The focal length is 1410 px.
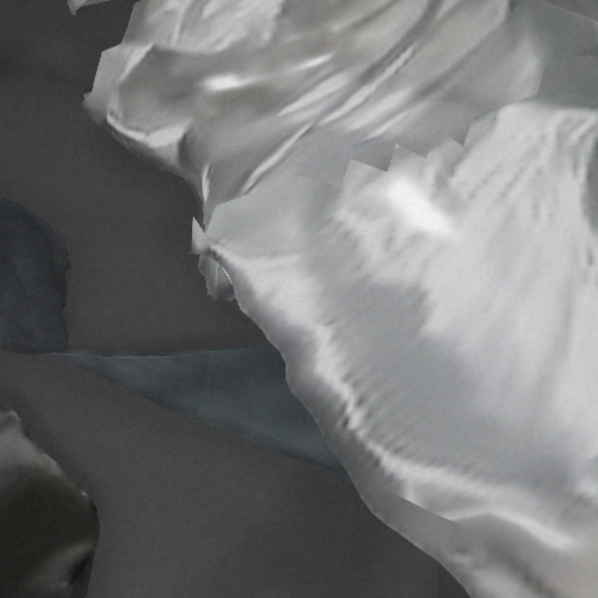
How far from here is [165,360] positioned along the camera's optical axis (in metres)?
0.283

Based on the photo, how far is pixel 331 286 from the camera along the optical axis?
0.147 metres

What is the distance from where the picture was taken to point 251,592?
0.299 meters

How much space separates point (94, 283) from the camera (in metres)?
0.332

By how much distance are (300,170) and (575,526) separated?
0.063 metres

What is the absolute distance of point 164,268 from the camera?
0.338 metres

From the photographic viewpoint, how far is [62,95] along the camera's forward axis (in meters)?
0.360

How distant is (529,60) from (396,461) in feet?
0.212

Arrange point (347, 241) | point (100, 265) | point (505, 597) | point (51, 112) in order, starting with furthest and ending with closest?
1. point (51, 112)
2. point (100, 265)
3. point (347, 241)
4. point (505, 597)

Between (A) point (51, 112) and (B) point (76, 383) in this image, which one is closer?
(B) point (76, 383)

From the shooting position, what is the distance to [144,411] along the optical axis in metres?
0.317

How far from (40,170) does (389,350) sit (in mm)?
221

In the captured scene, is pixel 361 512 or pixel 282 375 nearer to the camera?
pixel 282 375

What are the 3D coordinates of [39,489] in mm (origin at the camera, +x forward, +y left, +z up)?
(268, 50, -36)

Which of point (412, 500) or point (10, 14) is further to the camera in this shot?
point (10, 14)

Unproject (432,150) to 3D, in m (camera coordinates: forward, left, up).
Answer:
(0.155, -0.015, 0.016)

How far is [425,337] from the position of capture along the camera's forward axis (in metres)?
0.141

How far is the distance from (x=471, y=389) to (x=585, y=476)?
1.5cm

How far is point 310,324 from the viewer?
14.3cm

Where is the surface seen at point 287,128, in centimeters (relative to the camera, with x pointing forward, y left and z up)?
(18.5, 0.2, 2.2)

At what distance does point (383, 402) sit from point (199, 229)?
34 mm

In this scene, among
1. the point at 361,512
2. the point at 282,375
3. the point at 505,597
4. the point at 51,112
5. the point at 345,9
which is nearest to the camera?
the point at 505,597

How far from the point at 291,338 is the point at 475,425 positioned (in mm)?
22
